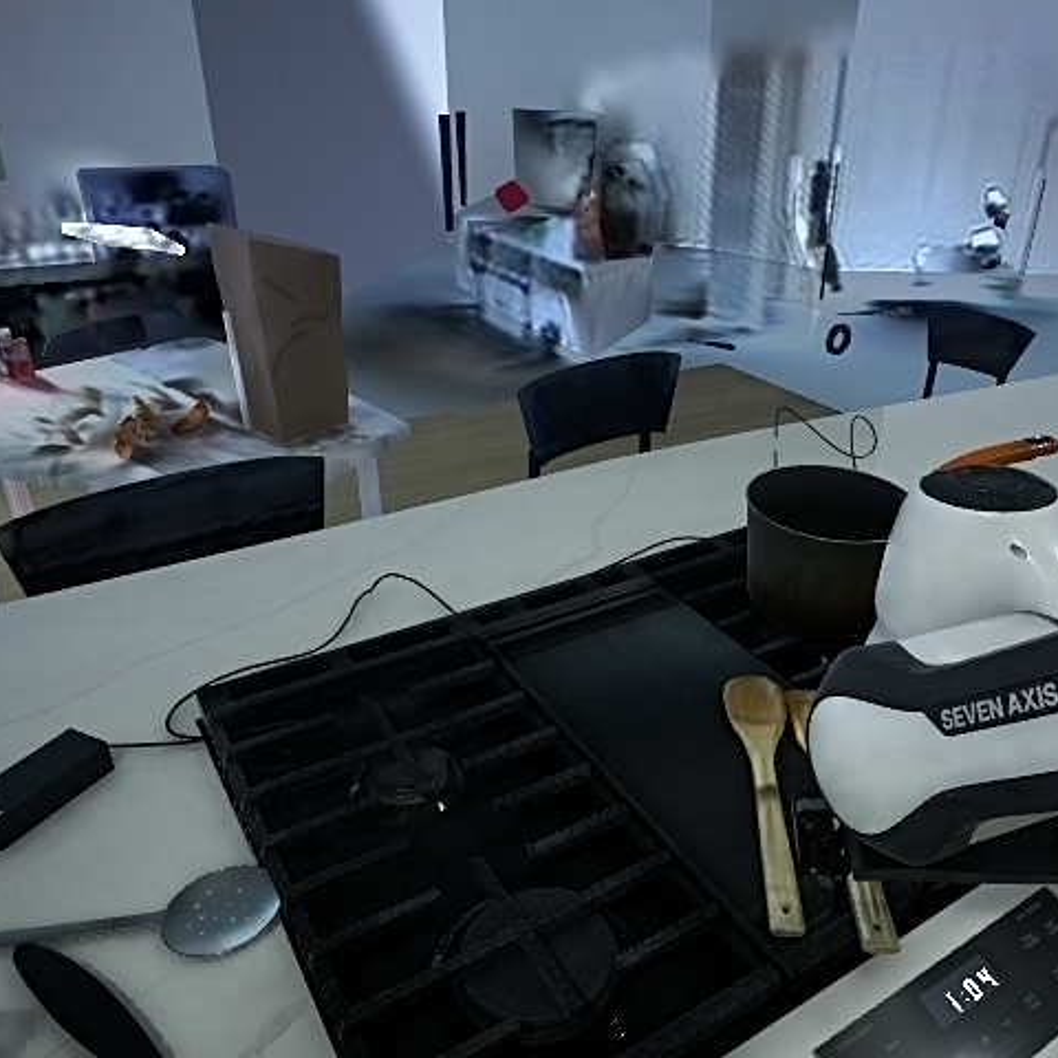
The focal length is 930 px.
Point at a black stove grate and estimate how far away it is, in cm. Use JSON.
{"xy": [746, 995], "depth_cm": 61.6}
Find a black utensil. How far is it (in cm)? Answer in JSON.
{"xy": [117, 1039], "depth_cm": 58.4}
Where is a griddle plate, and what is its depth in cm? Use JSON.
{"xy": [675, 761], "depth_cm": 82.8}
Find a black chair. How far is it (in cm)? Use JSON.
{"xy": [611, 389], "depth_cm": 164.9}
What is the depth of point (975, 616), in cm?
47.6
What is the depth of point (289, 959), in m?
0.665
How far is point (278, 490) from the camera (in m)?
1.388
